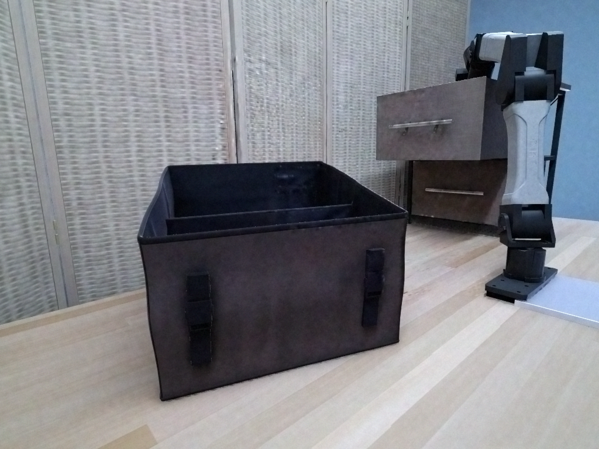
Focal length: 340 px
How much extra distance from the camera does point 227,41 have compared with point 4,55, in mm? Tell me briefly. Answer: 188 millimeters.
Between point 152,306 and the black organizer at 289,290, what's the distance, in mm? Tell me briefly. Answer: Straight line: 150 millimeters.
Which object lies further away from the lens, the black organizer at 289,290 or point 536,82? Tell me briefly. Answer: Point 536,82 lies farther out.
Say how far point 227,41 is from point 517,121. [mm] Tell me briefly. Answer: Approximately 661 millimeters.
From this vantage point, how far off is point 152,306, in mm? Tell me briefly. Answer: That's 352 millimeters.
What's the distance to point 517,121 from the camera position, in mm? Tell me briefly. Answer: The depth is 641 millimeters.
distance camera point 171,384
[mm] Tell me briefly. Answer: The camera is 377 millimeters from point 171,384.
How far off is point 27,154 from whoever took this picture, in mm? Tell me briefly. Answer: Its depth is about 676 millimeters.
